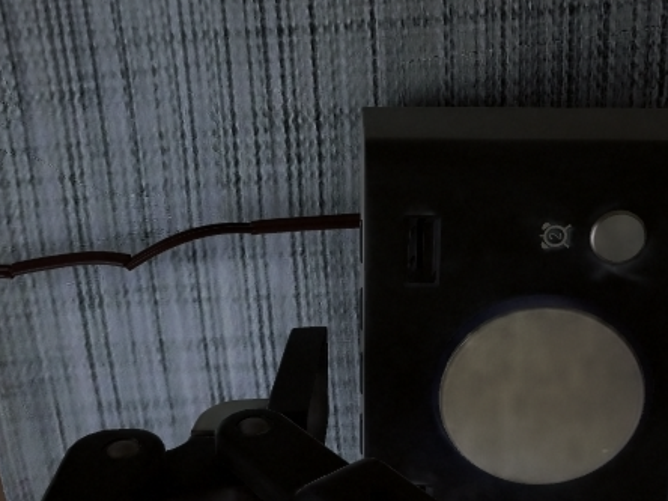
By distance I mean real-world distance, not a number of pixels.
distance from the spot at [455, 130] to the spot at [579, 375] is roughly 54 mm
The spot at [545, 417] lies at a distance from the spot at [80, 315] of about 139 mm.
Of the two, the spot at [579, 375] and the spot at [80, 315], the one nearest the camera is the spot at [579, 375].
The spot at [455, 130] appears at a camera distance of 157 mm.
